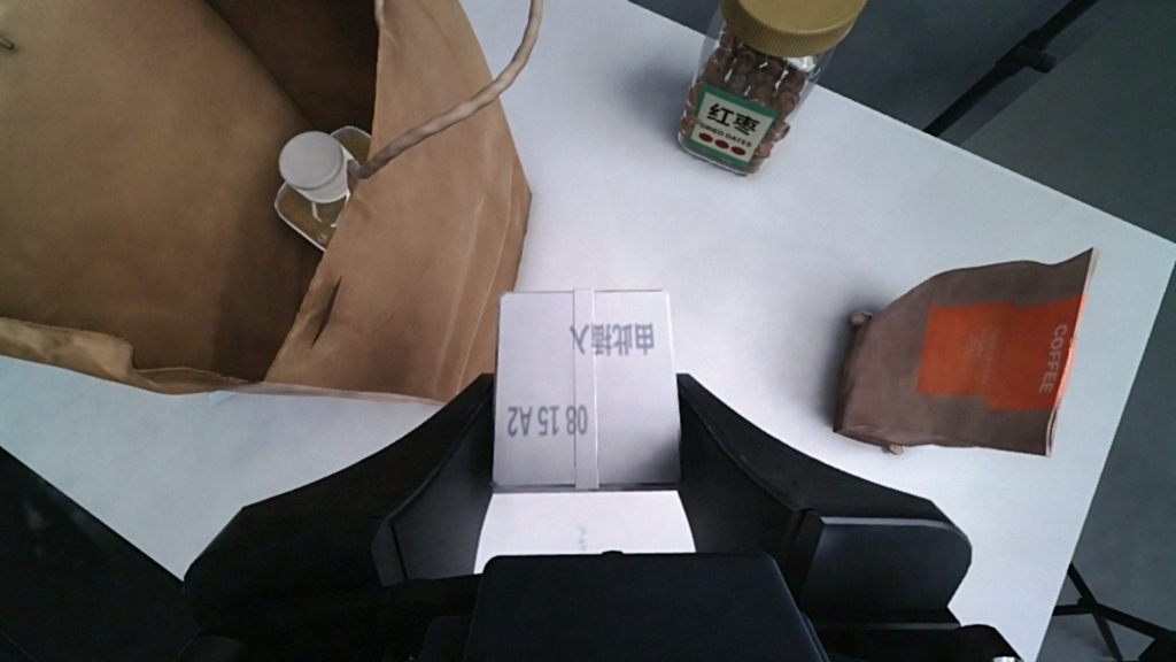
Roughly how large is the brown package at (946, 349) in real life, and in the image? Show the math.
True size ≈ 15.7 cm
Endpoints: (848, 348), (1073, 352)
Size in the image = √((1073 − 848)² + (352 − 348)²) = 225 px
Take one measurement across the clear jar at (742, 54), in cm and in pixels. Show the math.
True size ≈ 8.6 cm
Endpoints: (706, 33), (808, 94)
Size in the image = √((808 − 706)² + (94 − 33)²) = 119 px
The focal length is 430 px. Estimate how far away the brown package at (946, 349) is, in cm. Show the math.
Distance = focal length × true size / size in the image = 430 × 15.7 / 225 = 30.0 cm
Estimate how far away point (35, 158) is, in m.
0.197
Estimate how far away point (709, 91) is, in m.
0.346
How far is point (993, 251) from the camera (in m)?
0.403
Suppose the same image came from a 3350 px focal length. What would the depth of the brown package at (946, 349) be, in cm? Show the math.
Distance = focal length × true size / size in the image = 3350 × 15.7 / 225 = 233.8 cm
